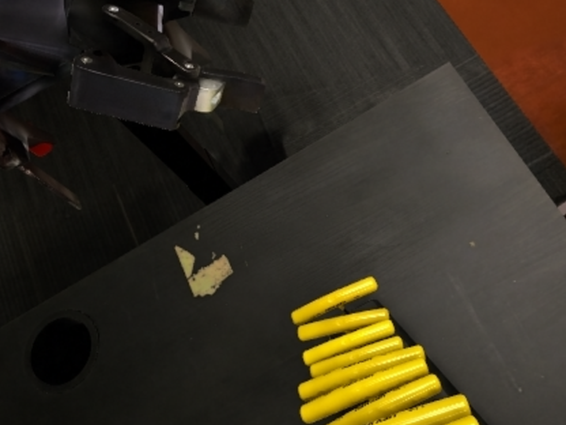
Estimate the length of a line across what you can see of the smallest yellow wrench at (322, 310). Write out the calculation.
Real span ≈ 7.8 cm
Edges: (294, 323), (376, 288)
Apparent span = √((376 - 294)² + (323 - 288)²) = 89 px
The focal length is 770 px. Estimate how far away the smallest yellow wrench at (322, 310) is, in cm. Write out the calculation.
Depth = focal length · real span / apparent span = 770 · 7.8 / 89 = 67.5 cm
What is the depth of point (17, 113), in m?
1.96
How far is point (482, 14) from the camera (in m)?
1.74
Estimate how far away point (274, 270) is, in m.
0.80
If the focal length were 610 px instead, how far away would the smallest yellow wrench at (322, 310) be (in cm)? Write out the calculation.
Depth = focal length · real span / apparent span = 610 · 7.8 / 89 = 53.5 cm
